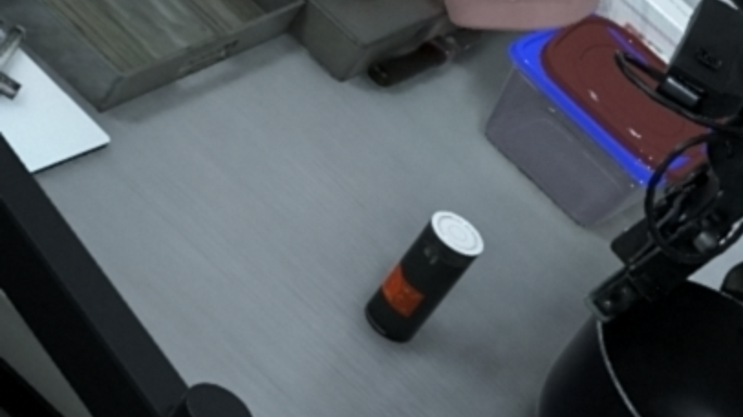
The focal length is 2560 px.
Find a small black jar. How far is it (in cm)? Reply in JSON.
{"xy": [414, 304], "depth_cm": 173.9}
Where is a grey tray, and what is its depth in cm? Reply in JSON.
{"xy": [379, 21], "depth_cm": 201.4}
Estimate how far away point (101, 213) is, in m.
1.675
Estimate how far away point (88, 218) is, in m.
1.663
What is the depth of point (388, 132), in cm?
197.3
